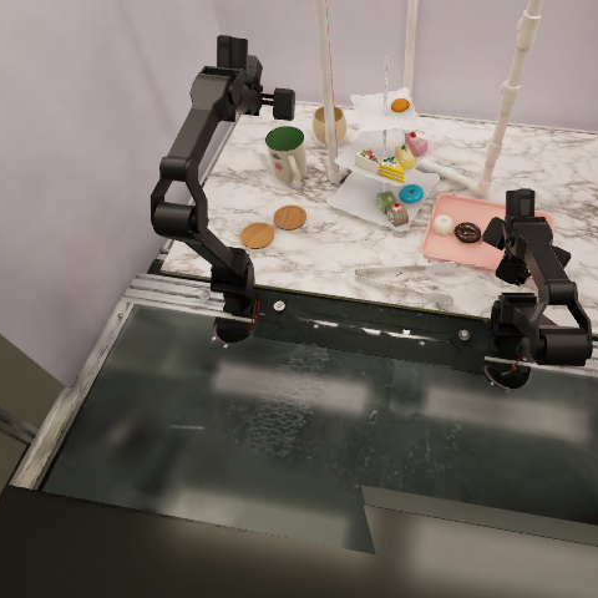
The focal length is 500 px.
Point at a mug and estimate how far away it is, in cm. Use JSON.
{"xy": [285, 138], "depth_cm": 138.0}
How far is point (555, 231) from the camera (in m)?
1.278
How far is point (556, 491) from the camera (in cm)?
92.5
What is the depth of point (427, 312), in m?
1.169
